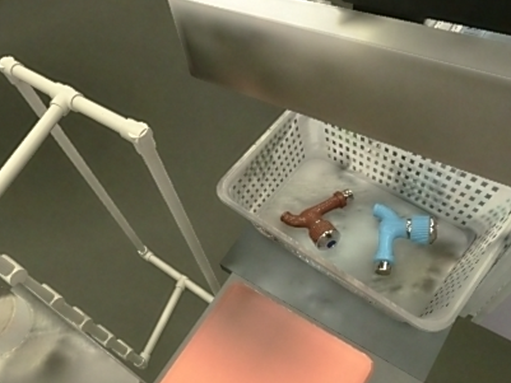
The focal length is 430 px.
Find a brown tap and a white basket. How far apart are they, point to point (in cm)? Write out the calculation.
Brown tap: at (320, 232), depth ≈ 60.2 cm
White basket: at (424, 276), depth ≈ 57.9 cm
Offset across the image ≈ 14.7 cm
Depth offset = 60.2 - 57.9 = 2.3 cm
Distance = √(offset across the image² + depth offset²) = √(14.7² + 2.3²) = 14.9 cm
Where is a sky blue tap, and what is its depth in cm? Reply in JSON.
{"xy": [412, 228], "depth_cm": 57.9}
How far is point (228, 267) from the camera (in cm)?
65.1
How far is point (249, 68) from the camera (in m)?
0.342
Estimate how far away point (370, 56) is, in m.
0.266
